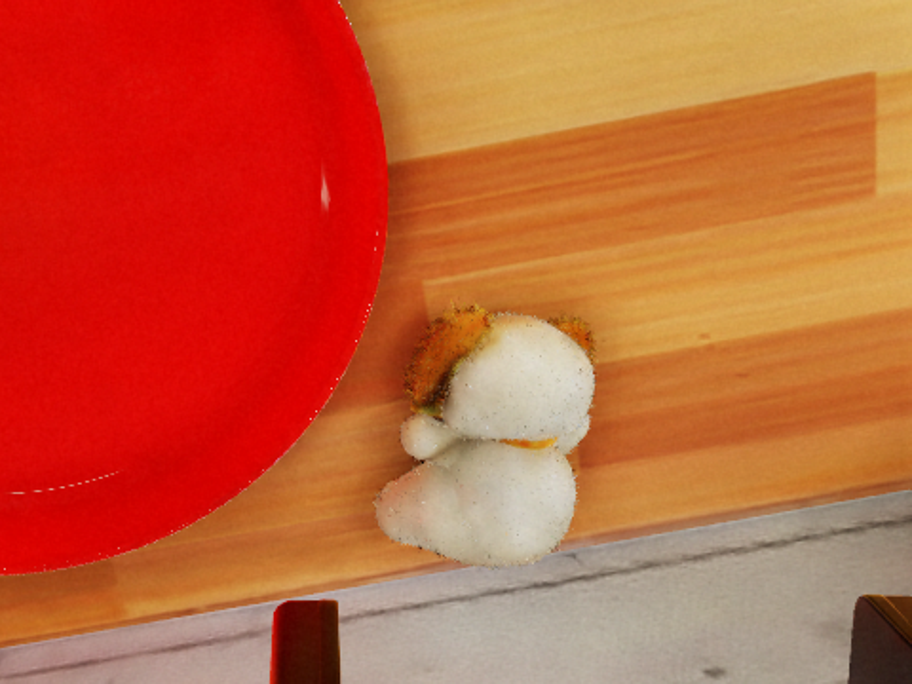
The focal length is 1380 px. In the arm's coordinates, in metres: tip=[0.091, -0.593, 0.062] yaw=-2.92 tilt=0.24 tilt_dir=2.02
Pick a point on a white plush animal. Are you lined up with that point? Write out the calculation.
White plush animal: at (504, 451)
Going straight down, the gripper lands at: (425, 201)
Gap right in the picture: about 0.015 m
Gap up in the picture: about -0.050 m
Picture right, in the arm's axes = (cos(yaw), sin(yaw)) = (cos(-2.92), sin(-2.92)) = (-0.976, -0.220)
Picture up, in the arm's axes = (-sin(yaw), cos(yaw)) = (0.220, -0.976)
Move = gap right * picture right + gap up * picture up = 0.015 * (-0.976, -0.220) + (-0.050) * (0.220, -0.976) = (-0.026, 0.046) m
New position = tip + move = (0.091, -0.593) + (-0.026, 0.046) = (0.065, -0.547) m
Length of the move = sqrt((-0.026)^2 + 0.046^2) = 0.053 m
Lined up (within 0.02 m)? 0.053 >= 0.02, so no
